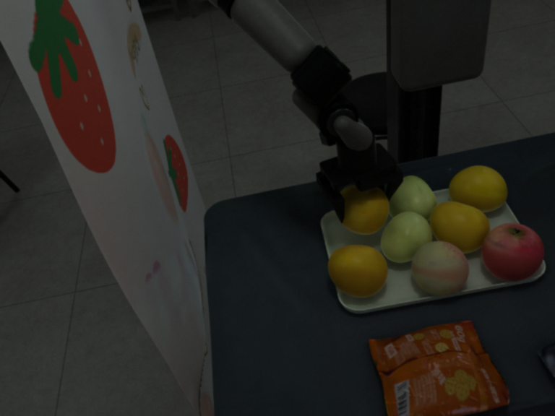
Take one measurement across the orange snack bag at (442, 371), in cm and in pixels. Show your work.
True size ≈ 14.6 cm
Endpoints: (382, 385), (491, 361)
Size in the image = √((491 - 382)² + (385 - 361)²) = 112 px
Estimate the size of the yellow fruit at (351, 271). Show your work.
True size ≈ 8.7 cm
Endpoints: (328, 271), (388, 271)
Size in the image = 388 - 328 = 60 px
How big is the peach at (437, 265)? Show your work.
True size ≈ 7.9 cm
Endpoints: (419, 248), (460, 288)
Size in the image = √((460 - 419)² + (288 - 248)²) = 57 px
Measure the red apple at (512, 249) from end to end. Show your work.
True size ≈ 8.3 cm
Endpoints: (512, 223), (512, 280)
Size in the image = 280 - 223 = 57 px
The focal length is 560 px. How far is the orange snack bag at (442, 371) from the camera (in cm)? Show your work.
Distance from the camera = focal length · true size / size in the image = 560 · 14.6 / 112 = 73.0 cm
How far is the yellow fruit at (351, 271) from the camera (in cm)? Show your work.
Distance from the camera = focal length · true size / size in the image = 560 · 8.7 / 60 = 81.2 cm
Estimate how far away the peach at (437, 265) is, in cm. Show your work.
Distance from the camera = focal length · true size / size in the image = 560 · 7.9 / 57 = 77.6 cm
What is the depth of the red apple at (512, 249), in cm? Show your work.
Distance from the camera = focal length · true size / size in the image = 560 · 8.3 / 57 = 81.5 cm
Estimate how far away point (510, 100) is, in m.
2.420
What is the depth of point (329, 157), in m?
2.307
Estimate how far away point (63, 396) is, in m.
1.653
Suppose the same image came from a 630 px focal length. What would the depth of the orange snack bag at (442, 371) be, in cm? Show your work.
Distance from the camera = focal length · true size / size in the image = 630 · 14.6 / 112 = 82.1 cm
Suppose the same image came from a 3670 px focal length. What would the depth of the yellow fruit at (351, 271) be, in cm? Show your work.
Distance from the camera = focal length · true size / size in the image = 3670 · 8.7 / 60 = 532.1 cm
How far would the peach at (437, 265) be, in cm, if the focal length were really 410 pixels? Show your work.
Distance from the camera = focal length · true size / size in the image = 410 · 7.9 / 57 = 56.8 cm
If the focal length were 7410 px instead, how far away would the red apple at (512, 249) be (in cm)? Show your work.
Distance from the camera = focal length · true size / size in the image = 7410 · 8.3 / 57 = 1079.0 cm
